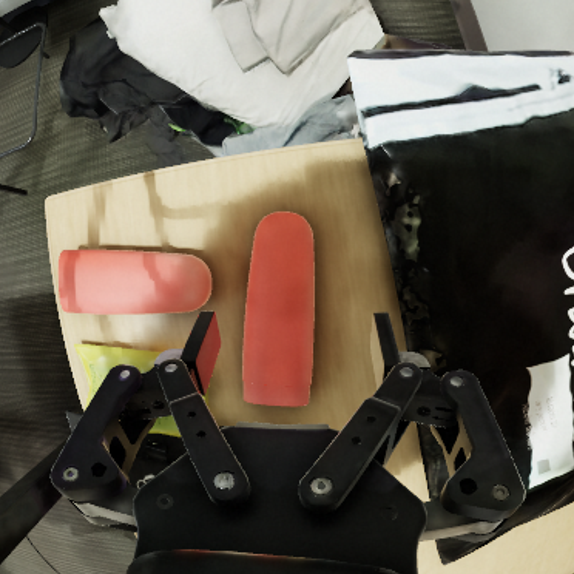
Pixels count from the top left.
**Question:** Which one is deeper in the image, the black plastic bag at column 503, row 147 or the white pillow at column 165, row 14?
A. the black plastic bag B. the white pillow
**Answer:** B

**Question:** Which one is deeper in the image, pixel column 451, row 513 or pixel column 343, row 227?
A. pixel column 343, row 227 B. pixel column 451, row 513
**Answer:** A

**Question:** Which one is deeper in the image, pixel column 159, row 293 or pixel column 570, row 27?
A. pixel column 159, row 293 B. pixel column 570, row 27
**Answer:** B

